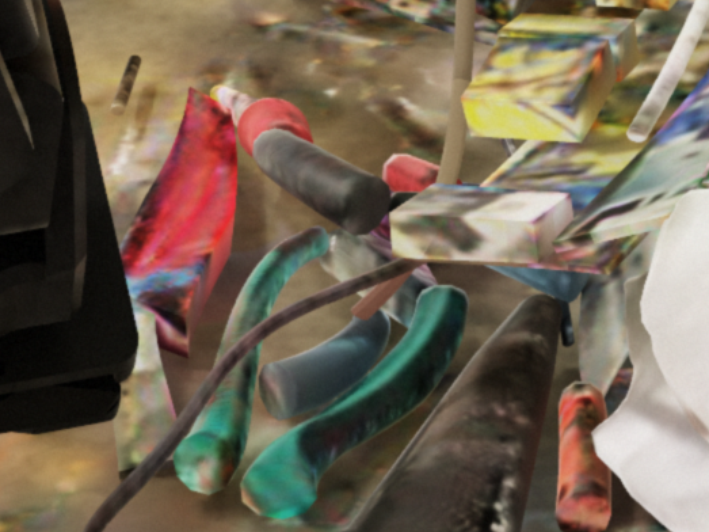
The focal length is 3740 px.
What's the straight distance from pixel (x=437, y=331) over to the green handled pliers seen at (x=353, y=424) (metres)? Roughly is fine. Tell me briefly. -> Approximately 0.04 meters.
What depth would a depth sensor at the camera report for the green handled pliers seen at (x=353, y=424) (metres)? Roughly is fine. Tell me briefly. -> Around 0.99 meters.
I want to know how far pixel (x=19, y=357) is from the camera. In metres, please. Roughly is fine. Tell me briefly. -> About 0.80 meters from the camera.
How far into the scene is pixel (x=548, y=247), counting from the camera (metres)? Roughly is fine. Tell me briefly. -> The camera is 0.91 meters from pixel (x=548, y=247).
If I'm looking through this camera, how far away is pixel (x=319, y=196) (metres)? Roughly is fine. Tell me briefly. -> Around 1.03 meters.
